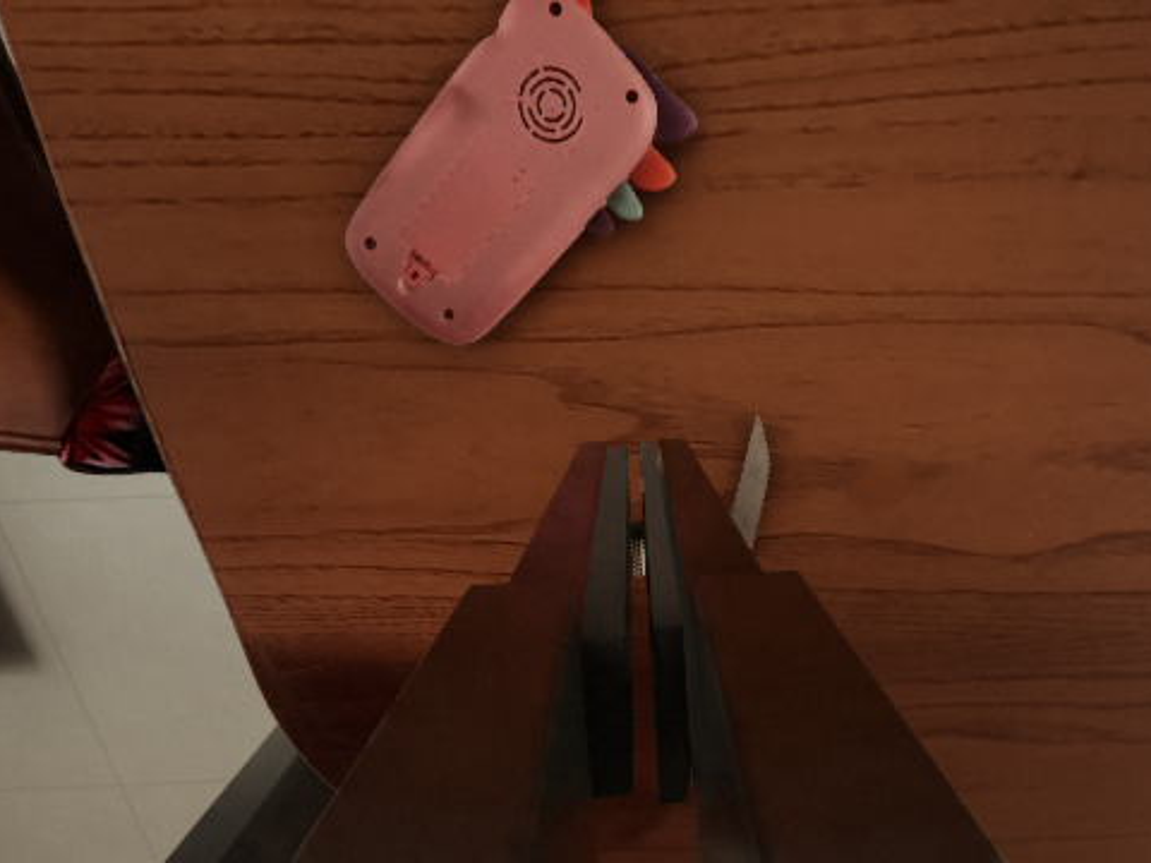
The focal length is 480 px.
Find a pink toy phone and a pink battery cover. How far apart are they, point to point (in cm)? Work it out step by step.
Pink toy phone: at (619, 106), depth ≈ 17.1 cm
Pink battery cover: at (478, 195), depth ≈ 17.8 cm
Difference in the image plane ≈ 6.0 cm
Depth difference = 17.8 - 17.1 = 0.7 cm
Distance = √(difference in the image plane² + depth difference²) = √(6.0² + 0.7²) = 6.0 cm
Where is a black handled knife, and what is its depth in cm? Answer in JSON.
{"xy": [751, 475], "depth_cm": 23.5}
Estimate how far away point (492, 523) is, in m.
0.244
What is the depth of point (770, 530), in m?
0.249
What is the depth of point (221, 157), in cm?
19.5
